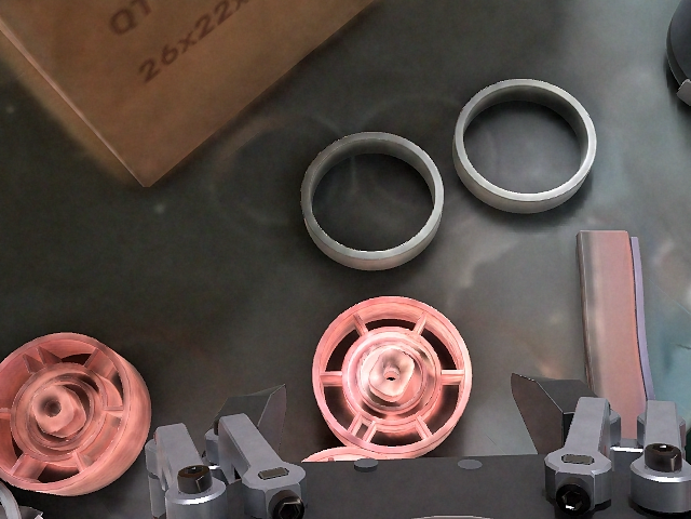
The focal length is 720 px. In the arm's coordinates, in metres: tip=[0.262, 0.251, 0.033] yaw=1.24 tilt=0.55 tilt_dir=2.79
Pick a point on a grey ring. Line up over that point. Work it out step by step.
Grey ring: at (559, 102)
Spot straight below the gripper: (396, 394)
Offset right in the image ≈ 0.077 m
Offset up in the image ≈ 0.121 m
Image right, in the arm's axes = (cos(yaw), sin(yaw)) = (cos(1.24), sin(1.24)) = (0.325, 0.946)
Image up, in the arm's axes = (-sin(yaw), cos(yaw)) = (-0.946, 0.325)
Move = offset right × image right + offset up × image up = 0.077 × (0.325, 0.946) + 0.121 × (-0.946, 0.325) = (-0.089, 0.112) m
New position = tip + move = (0.262, 0.251) + (-0.089, 0.112) = (0.173, 0.363) m
Length of the move = √((-0.089)² + 0.112²) = 0.143 m
Lined up already (within 0.02 m)? 0.143 ≥ 0.02, so no
